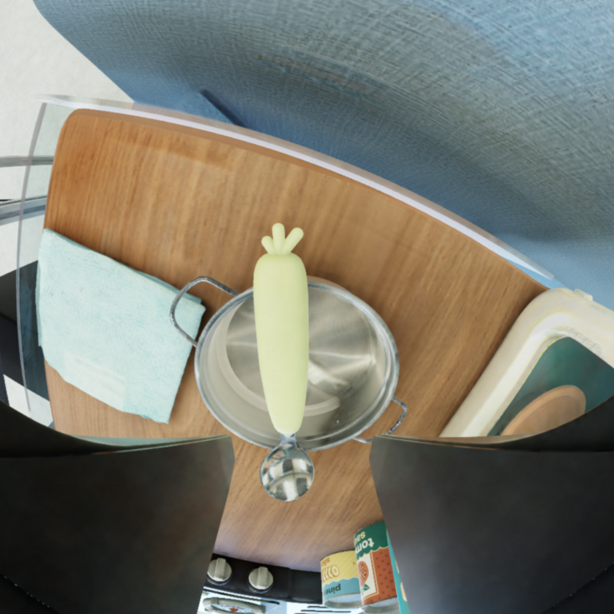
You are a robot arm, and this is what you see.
What distance is there between the spoon at pixel column 283, row 334 and the spot at column 501, row 231, in centimeters?
=> 31.1
how far apart the light blue cloth at pixel column 134, row 338 and the spot at column 179, row 193
Answer in centimeters.
=> 8.6
How far away from the viewer does the spoon at pixel column 283, row 334 sit, in centimeters?
=> 12.1
The spot at column 127, row 571 from the spot at column 64, row 269, distance, in centimeters?
=> 17.5
